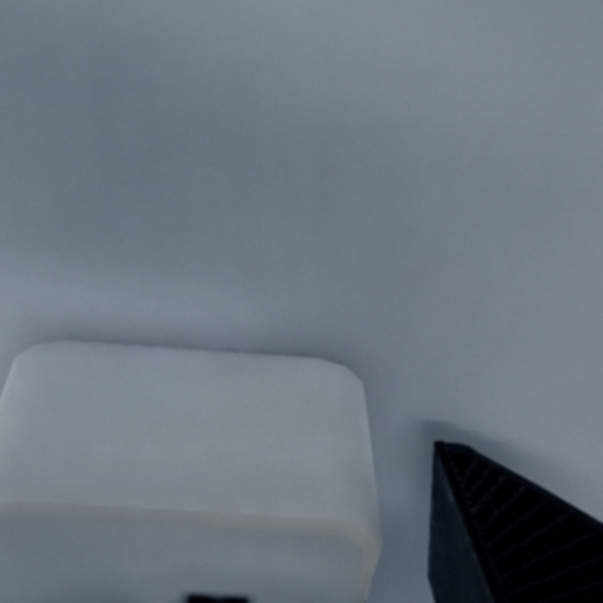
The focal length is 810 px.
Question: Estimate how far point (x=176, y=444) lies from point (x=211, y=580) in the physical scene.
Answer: roughly 2.1cm

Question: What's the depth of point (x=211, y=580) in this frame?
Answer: roughly 12.2cm

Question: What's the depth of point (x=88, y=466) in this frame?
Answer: roughly 11.5cm

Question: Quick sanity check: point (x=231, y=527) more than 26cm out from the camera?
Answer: no

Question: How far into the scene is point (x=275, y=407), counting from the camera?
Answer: roughly 12.8cm

